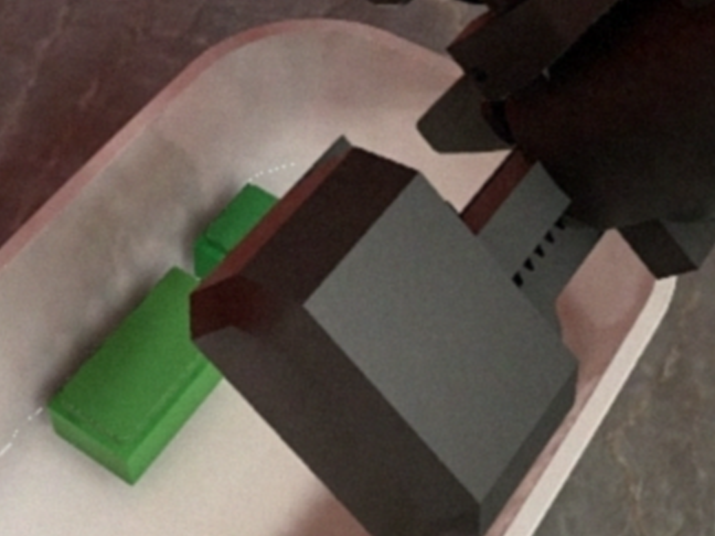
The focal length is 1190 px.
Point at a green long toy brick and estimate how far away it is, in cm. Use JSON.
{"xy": [162, 382], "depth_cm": 36.0}
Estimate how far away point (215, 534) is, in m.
0.360
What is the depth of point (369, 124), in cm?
41.1
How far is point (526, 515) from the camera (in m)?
0.294
